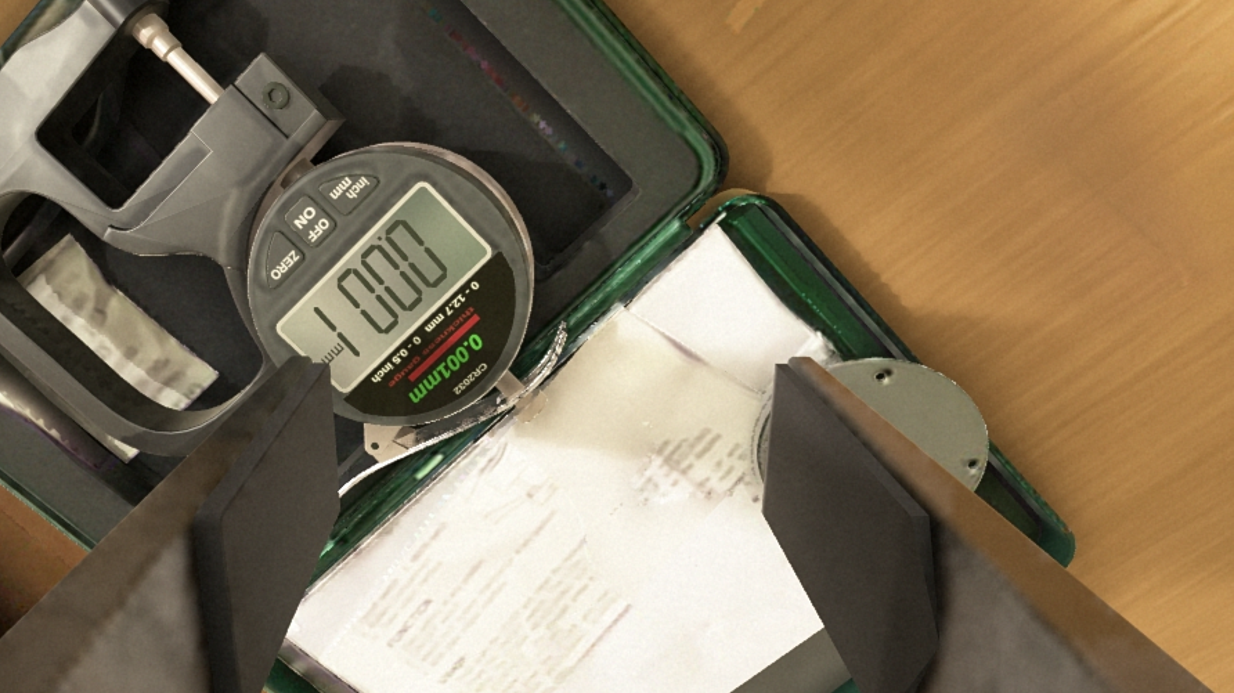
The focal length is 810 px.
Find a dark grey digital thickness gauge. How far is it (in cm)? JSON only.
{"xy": [440, 288], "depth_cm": 15.6}
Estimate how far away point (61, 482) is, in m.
0.196
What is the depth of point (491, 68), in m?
0.179
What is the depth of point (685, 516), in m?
0.206
